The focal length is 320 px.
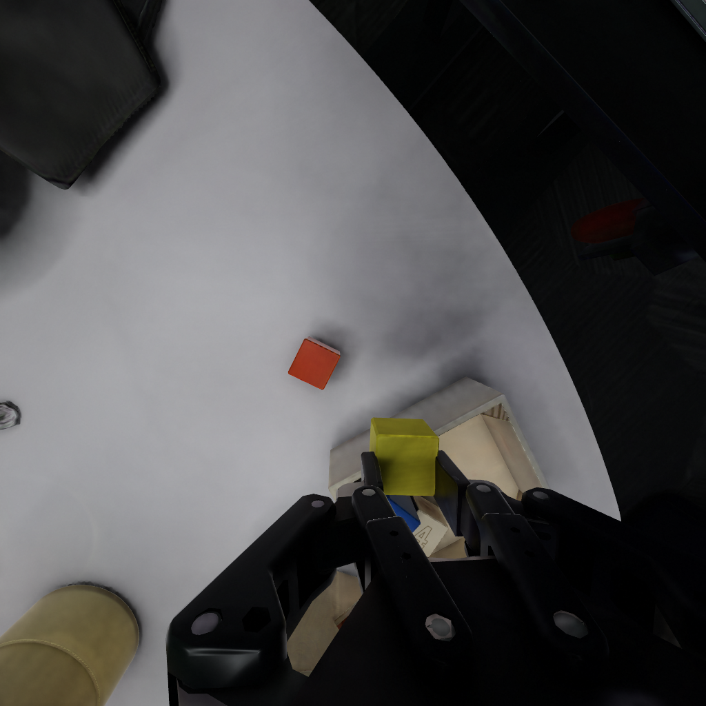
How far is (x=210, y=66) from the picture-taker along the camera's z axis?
236mm

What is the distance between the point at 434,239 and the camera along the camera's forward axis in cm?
25.7

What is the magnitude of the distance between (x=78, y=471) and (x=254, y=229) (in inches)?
9.59

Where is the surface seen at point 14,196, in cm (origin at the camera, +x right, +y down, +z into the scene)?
(-25.2, -11.7, 23.9)

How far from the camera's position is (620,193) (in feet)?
3.318

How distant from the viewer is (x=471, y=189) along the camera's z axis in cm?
87.8

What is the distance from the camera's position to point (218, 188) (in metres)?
0.245

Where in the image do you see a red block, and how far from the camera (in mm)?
(310, 369), 234 mm

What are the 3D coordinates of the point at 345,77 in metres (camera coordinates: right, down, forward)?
(-0.006, -0.207, 0.241)

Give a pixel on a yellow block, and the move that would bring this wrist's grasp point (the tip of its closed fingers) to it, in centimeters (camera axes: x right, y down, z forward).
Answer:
[398, 460], offset (-0.3, -0.7, -1.1)

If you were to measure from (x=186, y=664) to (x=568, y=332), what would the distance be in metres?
1.241

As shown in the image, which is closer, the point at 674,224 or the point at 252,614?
the point at 252,614

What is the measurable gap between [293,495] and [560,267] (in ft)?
3.643

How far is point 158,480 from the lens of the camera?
267 mm

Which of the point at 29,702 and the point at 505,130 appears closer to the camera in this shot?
the point at 29,702

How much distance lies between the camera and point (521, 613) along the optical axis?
7.0 centimetres

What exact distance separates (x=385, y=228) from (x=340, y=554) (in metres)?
0.224

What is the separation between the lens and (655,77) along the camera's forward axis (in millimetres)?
159

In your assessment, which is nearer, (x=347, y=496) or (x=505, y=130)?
(x=347, y=496)
